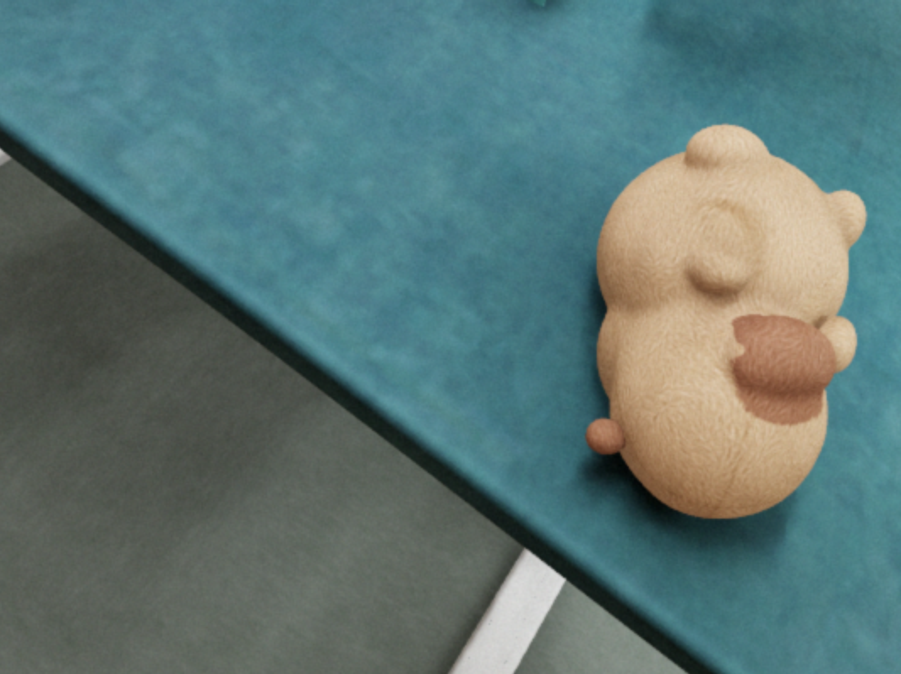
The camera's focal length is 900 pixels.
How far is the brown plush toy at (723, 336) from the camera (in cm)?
46.7
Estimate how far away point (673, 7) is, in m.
0.732
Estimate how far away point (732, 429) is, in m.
0.428
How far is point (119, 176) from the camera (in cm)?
48.9
